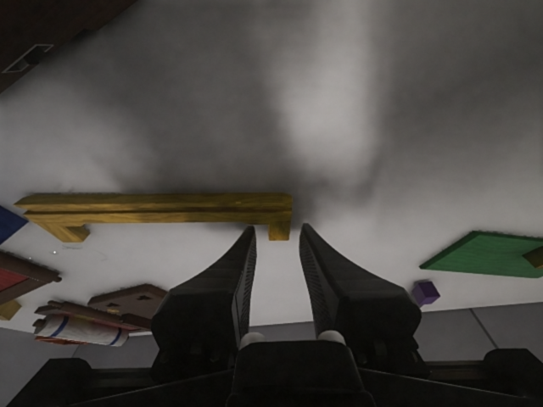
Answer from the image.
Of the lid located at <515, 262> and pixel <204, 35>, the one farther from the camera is the lid located at <515, 262>.
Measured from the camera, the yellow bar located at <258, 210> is 11.2 cm away.
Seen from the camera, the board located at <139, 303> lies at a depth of 22.4 cm.
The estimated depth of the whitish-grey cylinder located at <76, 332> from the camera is 26.5 cm.
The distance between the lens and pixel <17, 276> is 17.0 cm.
